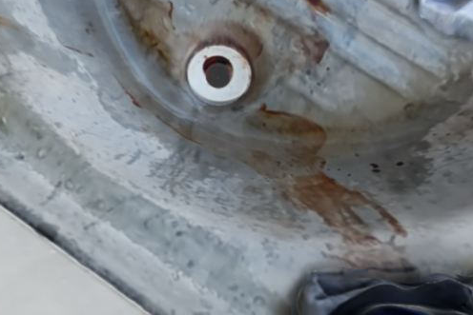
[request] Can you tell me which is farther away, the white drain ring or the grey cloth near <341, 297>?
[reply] the white drain ring
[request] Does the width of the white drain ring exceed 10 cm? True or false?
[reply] false
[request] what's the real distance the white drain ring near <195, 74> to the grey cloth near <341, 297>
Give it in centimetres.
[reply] 26.4 cm
